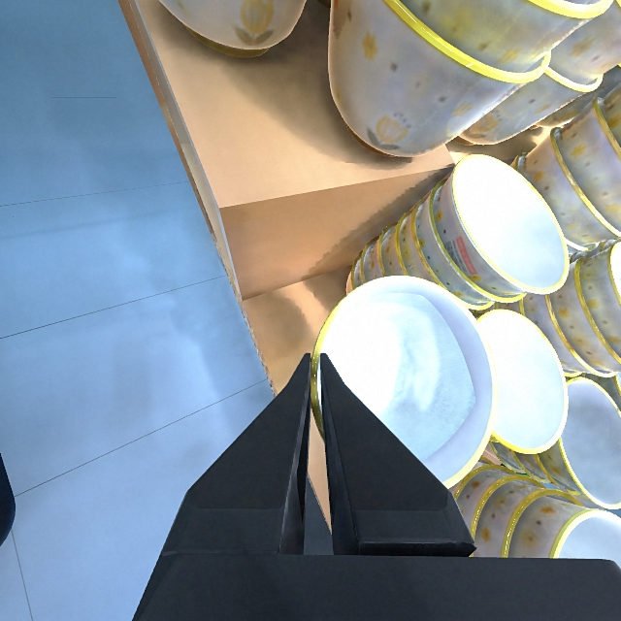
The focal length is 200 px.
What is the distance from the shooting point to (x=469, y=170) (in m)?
0.168

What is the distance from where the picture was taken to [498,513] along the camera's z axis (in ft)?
0.516

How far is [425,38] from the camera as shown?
0.251 feet

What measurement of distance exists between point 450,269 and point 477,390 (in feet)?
0.280

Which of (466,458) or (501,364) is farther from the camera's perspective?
(501,364)

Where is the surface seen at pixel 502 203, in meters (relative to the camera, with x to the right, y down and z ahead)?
(0.180, -0.101, 0.190)

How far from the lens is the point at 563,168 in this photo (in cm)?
16.3

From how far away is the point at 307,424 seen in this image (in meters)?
0.089

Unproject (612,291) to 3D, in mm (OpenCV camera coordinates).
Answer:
(240, -15, 161)

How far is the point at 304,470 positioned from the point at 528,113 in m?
0.274

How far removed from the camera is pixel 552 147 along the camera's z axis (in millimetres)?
171

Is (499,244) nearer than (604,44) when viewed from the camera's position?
No

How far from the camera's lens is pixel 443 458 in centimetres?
12.0

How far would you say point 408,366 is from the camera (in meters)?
0.169

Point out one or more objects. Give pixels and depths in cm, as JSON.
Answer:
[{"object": "white bowl", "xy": [490, 230], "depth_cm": 20.4}]

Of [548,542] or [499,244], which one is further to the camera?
[499,244]

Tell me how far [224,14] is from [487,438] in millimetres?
270

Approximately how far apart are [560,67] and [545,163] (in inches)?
2.85
